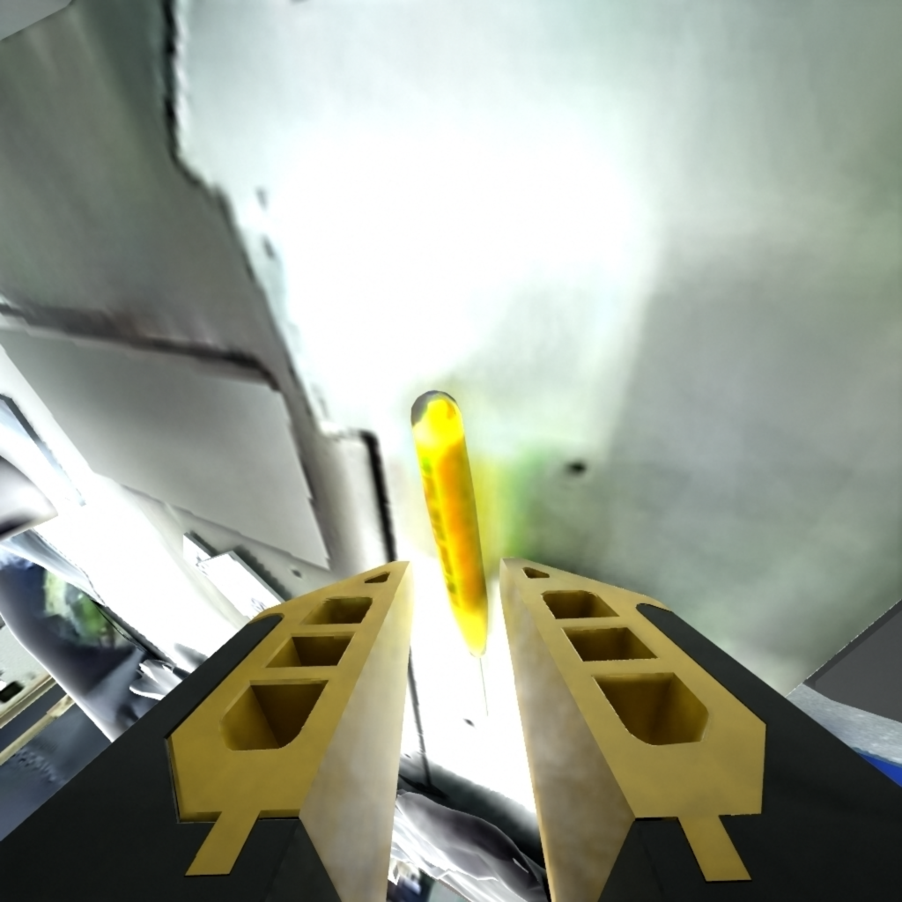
**Question:** What's the end-effector-frame vertical offset between the gripper's line and the surface at x=408, y=843? Roughly is fine.
**Answer:** 0.37 meters down

**Question:** The surface at x=61, y=474 or the surface at x=513, y=851 — which is the hand nearer to?
**Answer:** the surface at x=513, y=851

**Question:** Determine the left-right offset of the surface at x=408, y=843 from the fingertips. Roughly is fine.
**Answer:** 0.04 meters left

**Question:** The surface at x=408, y=843: how far in front of the fingers, along the direction the hand points? Roughly is fine.
**Answer:** 0.05 meters

